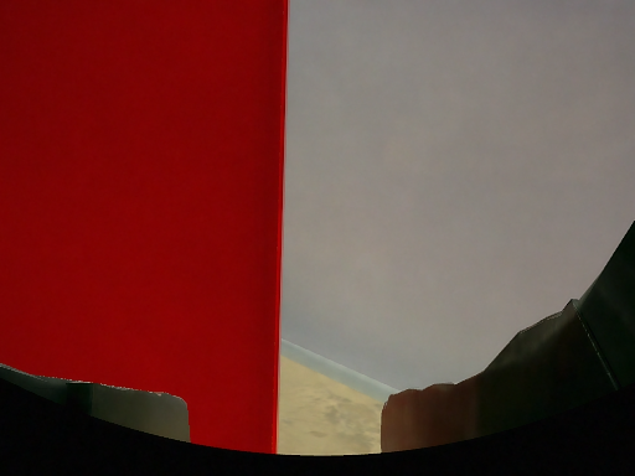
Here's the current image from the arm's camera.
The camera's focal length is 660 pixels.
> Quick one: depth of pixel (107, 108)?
196 millimeters
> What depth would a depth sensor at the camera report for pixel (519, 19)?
443 millimeters
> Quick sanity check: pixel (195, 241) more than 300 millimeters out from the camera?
no
